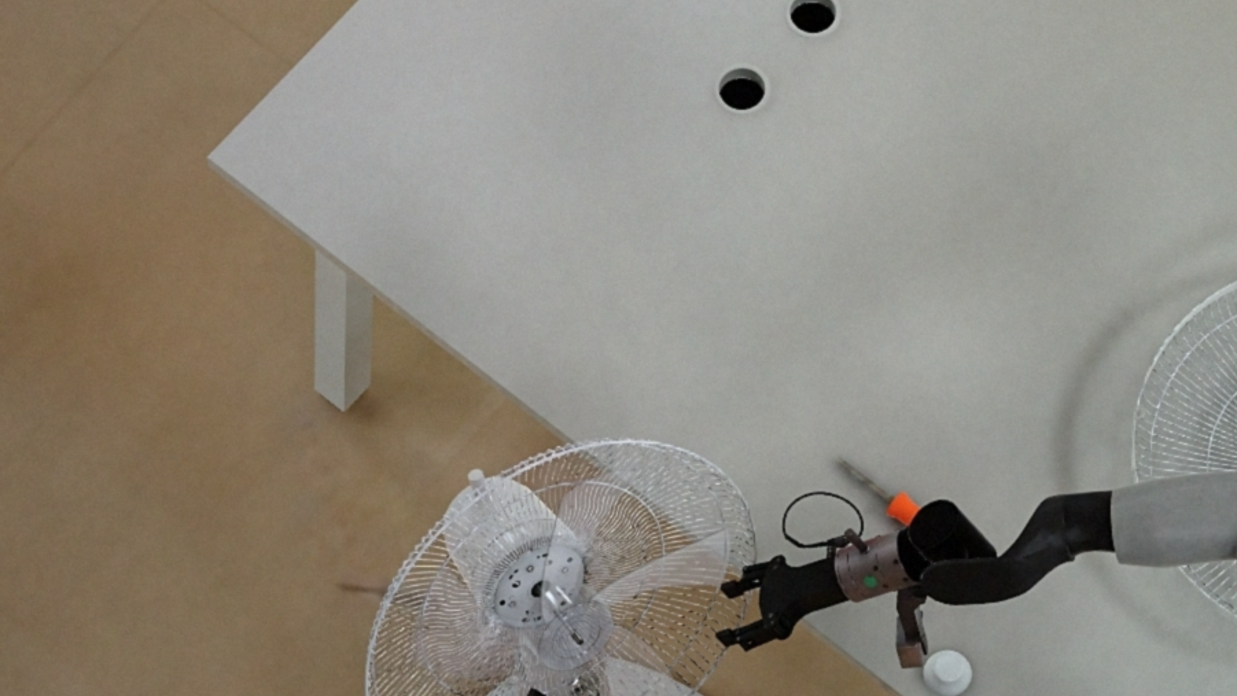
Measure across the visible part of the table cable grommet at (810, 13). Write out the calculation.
True size ~ 6.4 cm
Endpoints: (784, 13), (841, 13)
Size in the image = 841 - 784 = 57 px
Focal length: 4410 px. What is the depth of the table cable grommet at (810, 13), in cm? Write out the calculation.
Depth = focal length * true size / size in the image = 4410 * 6.4 / 57 = 495.2 cm
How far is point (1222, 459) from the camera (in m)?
4.73
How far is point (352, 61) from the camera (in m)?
4.92
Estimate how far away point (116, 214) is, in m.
5.68
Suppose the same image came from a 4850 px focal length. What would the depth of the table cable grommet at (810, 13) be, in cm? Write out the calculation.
Depth = focal length * true size / size in the image = 4850 * 6.4 / 57 = 544.6 cm
